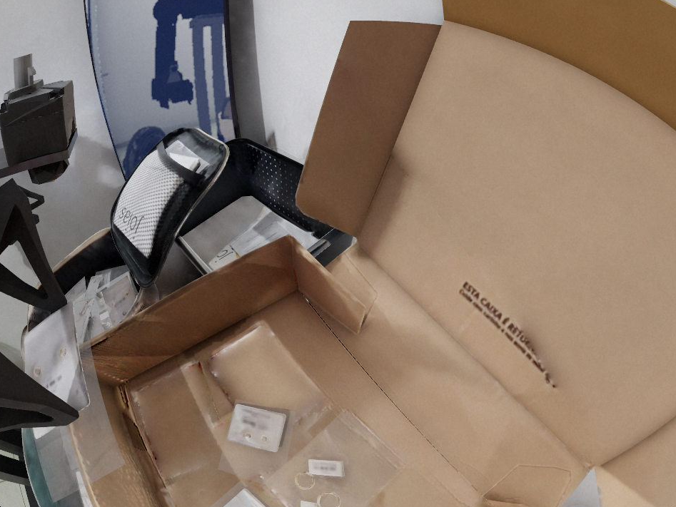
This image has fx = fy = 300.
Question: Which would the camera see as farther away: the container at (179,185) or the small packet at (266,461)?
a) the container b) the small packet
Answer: a

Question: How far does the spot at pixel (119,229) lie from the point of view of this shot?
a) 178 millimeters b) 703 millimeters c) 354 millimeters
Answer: c

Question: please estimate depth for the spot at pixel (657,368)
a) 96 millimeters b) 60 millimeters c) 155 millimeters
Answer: a

